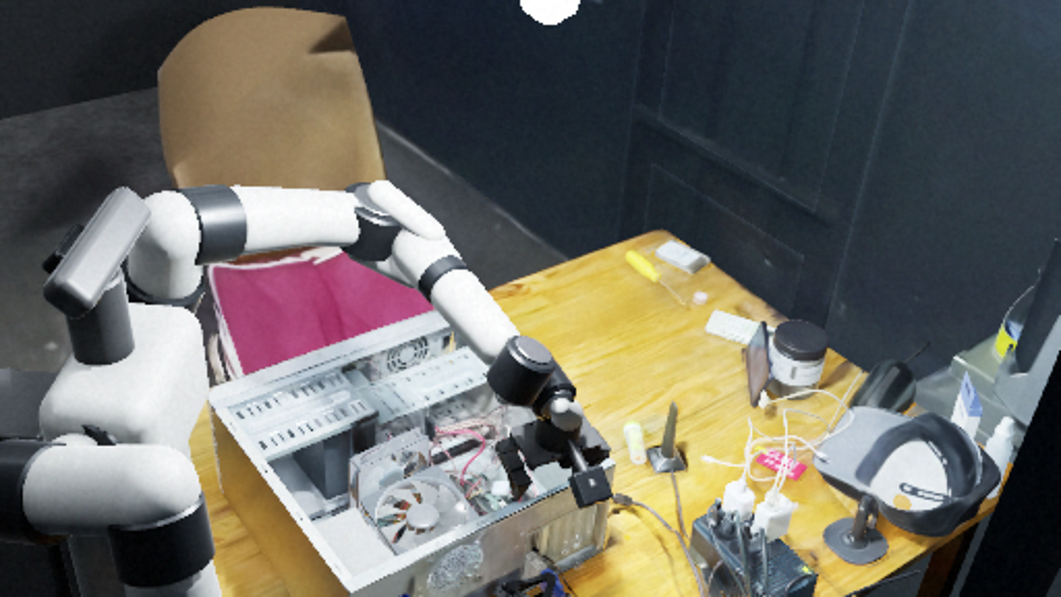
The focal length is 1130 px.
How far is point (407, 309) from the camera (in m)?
2.478
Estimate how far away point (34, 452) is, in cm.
102.9
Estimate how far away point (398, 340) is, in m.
1.742
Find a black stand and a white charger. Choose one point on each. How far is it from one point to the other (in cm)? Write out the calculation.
Black stand: at (863, 544), depth ≈ 166.8 cm
White charger: at (734, 500), depth ≈ 160.9 cm
Offset across the image ≈ 21.5 cm
Depth offset = 166.8 - 160.9 = 5.9 cm
Straight-line distance = sqrt(offset across the image^2 + depth offset^2) = sqrt(21.5^2 + 5.9^2) = 22.3 cm
